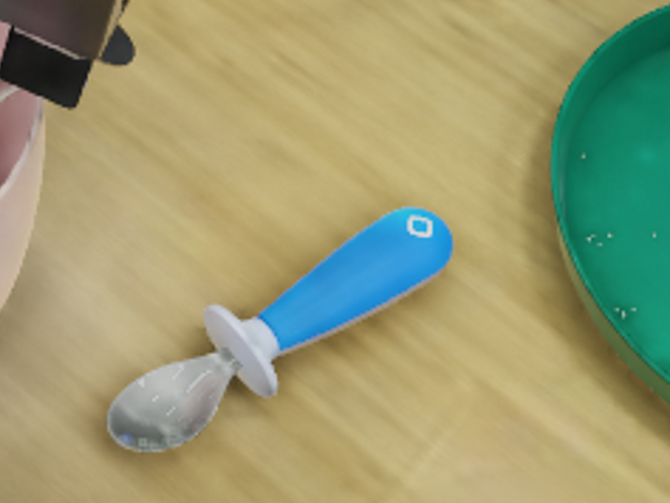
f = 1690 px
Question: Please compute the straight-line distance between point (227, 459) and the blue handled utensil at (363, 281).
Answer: 6.7 cm

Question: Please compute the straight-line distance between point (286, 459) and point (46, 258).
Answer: 9.8 cm

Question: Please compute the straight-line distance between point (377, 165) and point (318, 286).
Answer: 6.7 cm

